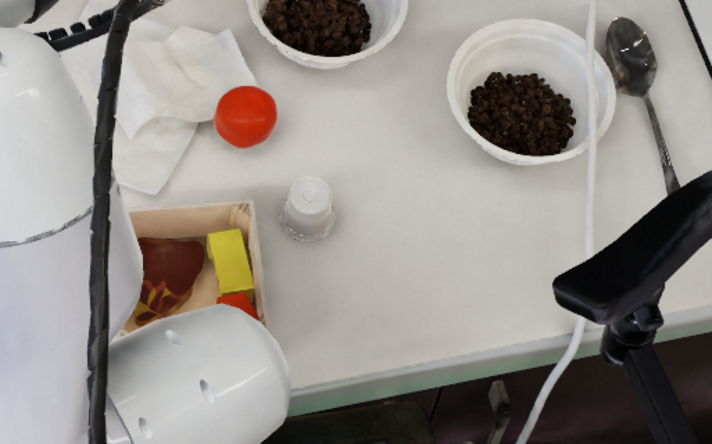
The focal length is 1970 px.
the spot at pixel [503, 343] observed depth	1.74 metres
Euclidean distance the metal spoon @ [628, 40] to the white container @ [385, 9]	0.24 metres
viewer distance to the white container @ [385, 9]	1.87 metres
the metal spoon @ [628, 40] distance from viewpoint	1.90 metres
